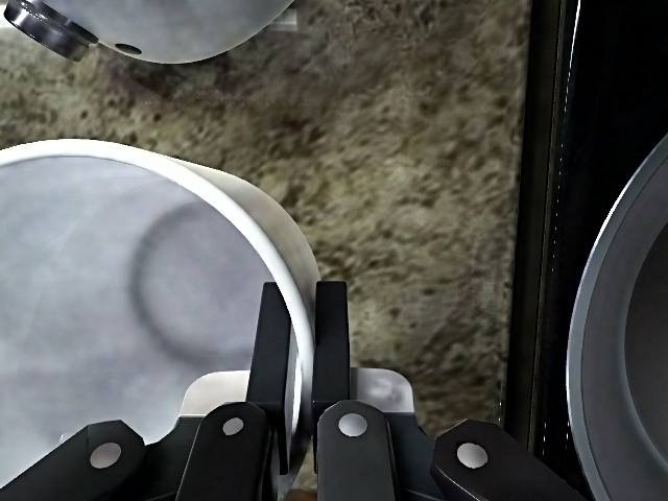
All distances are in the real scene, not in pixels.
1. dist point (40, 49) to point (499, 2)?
Roughly 29.9 centimetres
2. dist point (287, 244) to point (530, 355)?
Roughly 26.4 centimetres
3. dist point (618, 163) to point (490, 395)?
Roughly 17.4 centimetres
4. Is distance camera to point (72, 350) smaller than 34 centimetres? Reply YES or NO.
YES
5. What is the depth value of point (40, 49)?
Roughly 36.8 centimetres
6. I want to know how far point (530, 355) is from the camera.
Roughly 34.5 centimetres
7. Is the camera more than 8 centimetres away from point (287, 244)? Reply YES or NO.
YES
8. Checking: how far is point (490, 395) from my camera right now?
Roughly 38.4 centimetres
